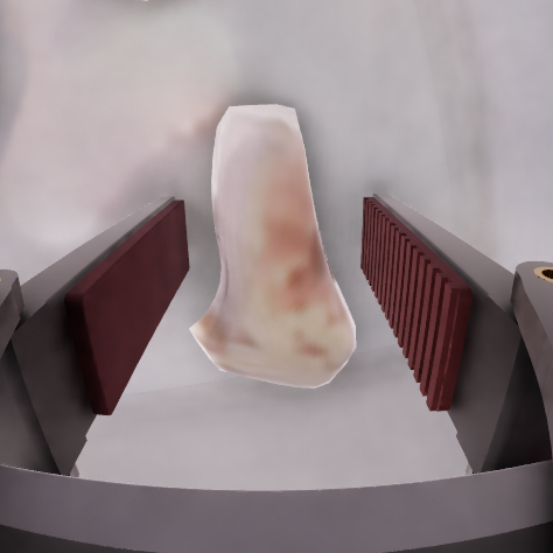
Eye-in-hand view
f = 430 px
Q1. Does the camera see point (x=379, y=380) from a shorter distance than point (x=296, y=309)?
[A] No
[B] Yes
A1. [A] No

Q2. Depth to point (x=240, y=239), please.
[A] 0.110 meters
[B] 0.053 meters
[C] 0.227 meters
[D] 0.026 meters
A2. [A] 0.110 meters

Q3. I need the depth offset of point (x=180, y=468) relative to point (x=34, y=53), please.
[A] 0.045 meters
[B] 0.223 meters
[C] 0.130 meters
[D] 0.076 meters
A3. [A] 0.045 meters

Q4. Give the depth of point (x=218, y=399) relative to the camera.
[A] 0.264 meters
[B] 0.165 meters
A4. [B] 0.165 meters

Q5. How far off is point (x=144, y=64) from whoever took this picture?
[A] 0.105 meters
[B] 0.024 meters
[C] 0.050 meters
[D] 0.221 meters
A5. [A] 0.105 meters

